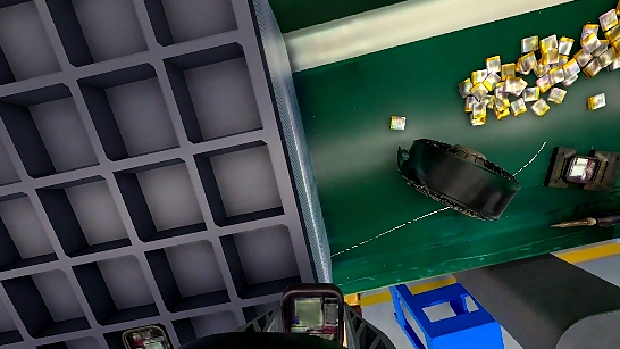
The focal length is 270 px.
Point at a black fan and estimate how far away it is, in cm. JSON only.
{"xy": [436, 159], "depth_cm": 26.5}
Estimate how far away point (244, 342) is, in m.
0.027
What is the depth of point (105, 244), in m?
0.196
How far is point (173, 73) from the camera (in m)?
0.165
